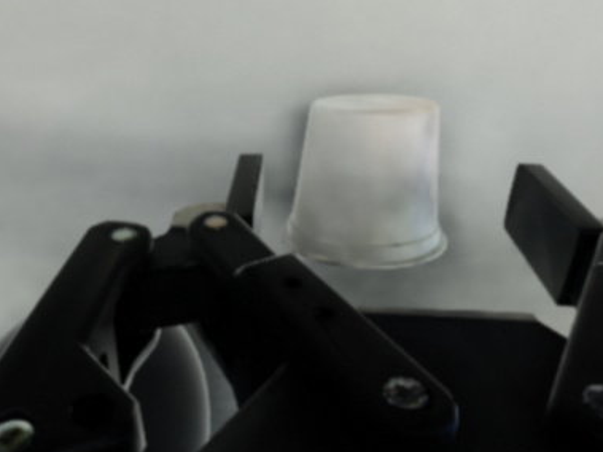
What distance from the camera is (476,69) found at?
18.4cm

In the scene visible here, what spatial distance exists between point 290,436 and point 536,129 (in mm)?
157

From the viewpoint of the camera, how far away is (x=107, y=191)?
0.670 feet

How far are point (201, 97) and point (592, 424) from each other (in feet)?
0.491

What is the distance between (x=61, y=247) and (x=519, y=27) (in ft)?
0.599

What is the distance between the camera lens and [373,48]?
0.588 feet

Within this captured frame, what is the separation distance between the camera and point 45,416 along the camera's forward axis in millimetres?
73

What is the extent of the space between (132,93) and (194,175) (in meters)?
0.037

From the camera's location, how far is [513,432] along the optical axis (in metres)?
0.079

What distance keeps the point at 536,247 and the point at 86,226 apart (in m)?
0.156

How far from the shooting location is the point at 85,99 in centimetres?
18.6

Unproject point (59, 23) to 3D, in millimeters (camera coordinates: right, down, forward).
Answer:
(-79, -66, 173)

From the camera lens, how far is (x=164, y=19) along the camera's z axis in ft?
0.567

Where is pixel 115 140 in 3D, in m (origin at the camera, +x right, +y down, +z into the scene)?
(-0.066, -0.031, 0.194)

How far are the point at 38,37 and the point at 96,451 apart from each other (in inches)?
5.92

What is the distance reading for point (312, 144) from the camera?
0.167 metres

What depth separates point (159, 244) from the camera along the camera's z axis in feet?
0.388

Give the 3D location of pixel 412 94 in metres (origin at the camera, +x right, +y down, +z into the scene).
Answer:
(0.037, -0.045, 0.188)
